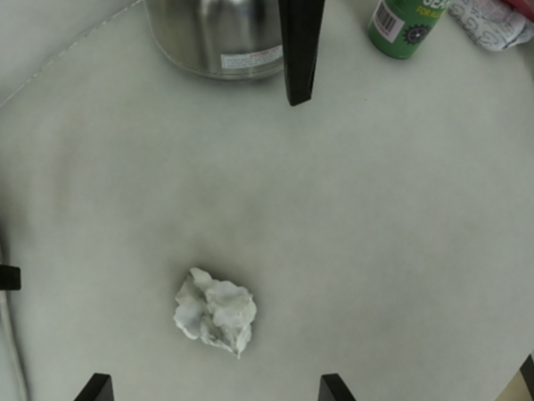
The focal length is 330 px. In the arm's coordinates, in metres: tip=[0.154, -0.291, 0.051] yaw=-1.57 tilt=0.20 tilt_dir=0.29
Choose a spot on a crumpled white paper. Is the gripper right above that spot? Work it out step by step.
Crumpled white paper: pixel (229, 311)
Spot straight below the gripper: (224, 344)
Error right in the image ≈ 0.004 m
Error up in the image ≈ 0.024 m
Image right, in the arm's axes = (cos(yaw), sin(yaw)) = (cos(-1.57), sin(-1.57)) = (0.001, -1.000)
Image up, in the arm's axes = (-sin(yaw), cos(yaw)) = (1.000, 0.001)
Move = error right * image right + error up * image up = 0.004 * (0.001, -1.000) + 0.024 * (1.000, 0.001) = (0.024, -0.004) m
New position = tip + move = (0.154, -0.291) + (0.024, -0.004) = (0.178, -0.295) m
Length of the move = sqrt(0.024^2 + (-0.004)^2) = 0.024 m
Lined up (within 0.02 m)? 0.024 >= 0.02, so no
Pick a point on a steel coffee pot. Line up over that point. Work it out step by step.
Steel coffee pot: pixel (240, 21)
Spot straight below the gripper: (224, 344)
Error right in the image ≈ 0.015 m
Error up in the image ≈ 0.229 m
Image right, in the arm's axes = (cos(yaw), sin(yaw)) = (cos(-1.57), sin(-1.57)) = (0.001, -1.000)
Image up, in the arm's axes = (-sin(yaw), cos(yaw)) = (1.000, 0.001)
Move = error right * image right + error up * image up = 0.015 * (0.001, -1.000) + 0.229 * (1.000, 0.001) = (0.229, -0.015) m
New position = tip + move = (0.154, -0.291) + (0.229, -0.015) = (0.383, -0.306) m
Length of the move = sqrt(0.229^2 + (-0.015)^2) = 0.229 m
Lined up before the move (within 0.02 m)? 0.229 >= 0.02, so no
